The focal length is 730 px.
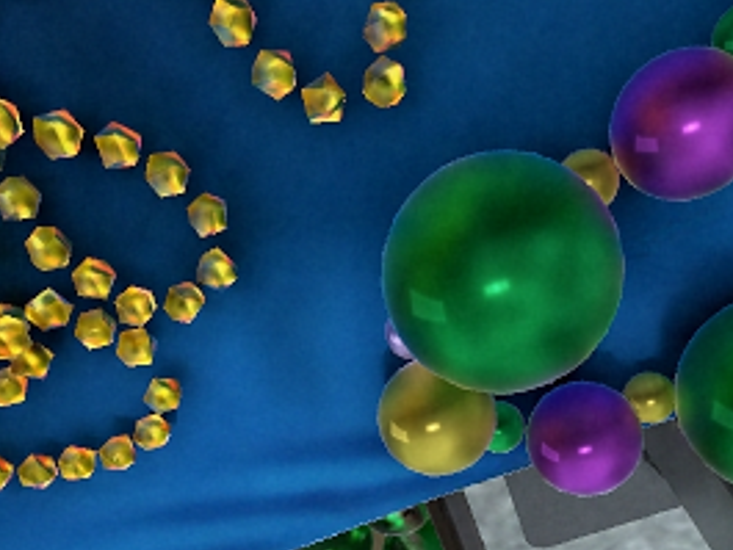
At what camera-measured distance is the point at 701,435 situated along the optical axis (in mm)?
163

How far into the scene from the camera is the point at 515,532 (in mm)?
973

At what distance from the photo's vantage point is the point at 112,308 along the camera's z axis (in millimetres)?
180

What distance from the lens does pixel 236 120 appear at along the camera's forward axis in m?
0.165

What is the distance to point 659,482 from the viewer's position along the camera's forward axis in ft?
2.954

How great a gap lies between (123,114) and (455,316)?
0.085 m

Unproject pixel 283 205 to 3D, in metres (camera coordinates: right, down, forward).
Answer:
(-0.019, -0.014, 0.172)

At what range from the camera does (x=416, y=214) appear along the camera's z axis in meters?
0.141

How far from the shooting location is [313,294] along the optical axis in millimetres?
181

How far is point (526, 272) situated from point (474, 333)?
0.047 feet

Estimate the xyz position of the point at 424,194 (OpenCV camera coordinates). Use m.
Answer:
(0.012, -0.014, 0.143)

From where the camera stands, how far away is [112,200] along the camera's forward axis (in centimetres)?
17.0

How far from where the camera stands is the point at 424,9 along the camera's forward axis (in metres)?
0.159

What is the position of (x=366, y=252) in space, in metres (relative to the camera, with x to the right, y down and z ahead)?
(0.001, -0.004, 0.178)
